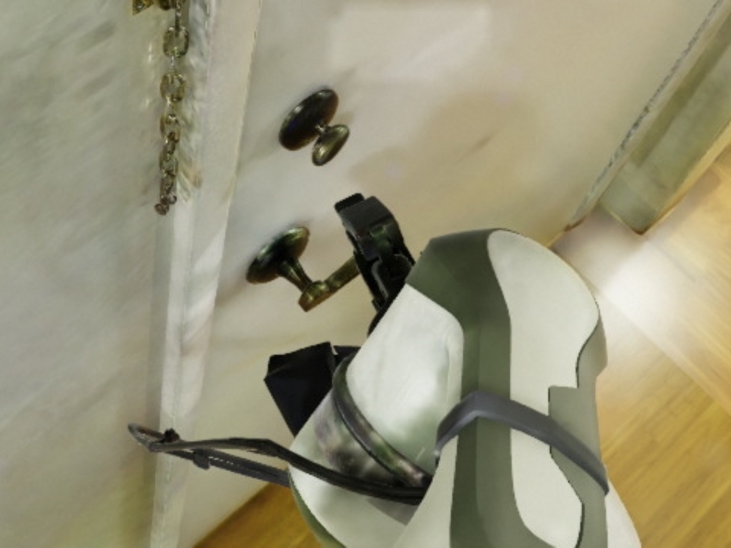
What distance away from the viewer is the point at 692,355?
2.09 m

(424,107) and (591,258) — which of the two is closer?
(424,107)

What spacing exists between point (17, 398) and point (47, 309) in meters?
0.10

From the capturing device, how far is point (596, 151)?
177.9 centimetres

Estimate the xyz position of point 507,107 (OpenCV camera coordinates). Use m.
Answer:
(0.144, -0.169, 1.197)

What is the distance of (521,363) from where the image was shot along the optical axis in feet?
1.56

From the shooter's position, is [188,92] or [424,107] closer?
[188,92]

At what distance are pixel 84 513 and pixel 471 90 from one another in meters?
0.56

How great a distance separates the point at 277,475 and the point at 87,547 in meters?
0.55

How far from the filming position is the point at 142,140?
65.9 centimetres

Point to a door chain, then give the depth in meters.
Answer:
(160,209), 0.707 meters

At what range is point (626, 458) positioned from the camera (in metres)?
1.98

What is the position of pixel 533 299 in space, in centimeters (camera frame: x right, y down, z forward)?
(7.3, 1.1, 51.5)

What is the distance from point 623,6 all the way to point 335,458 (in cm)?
82.7

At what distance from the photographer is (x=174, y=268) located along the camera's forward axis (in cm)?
83.3

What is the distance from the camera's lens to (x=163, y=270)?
0.83 meters

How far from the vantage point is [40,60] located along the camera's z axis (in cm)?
52.6
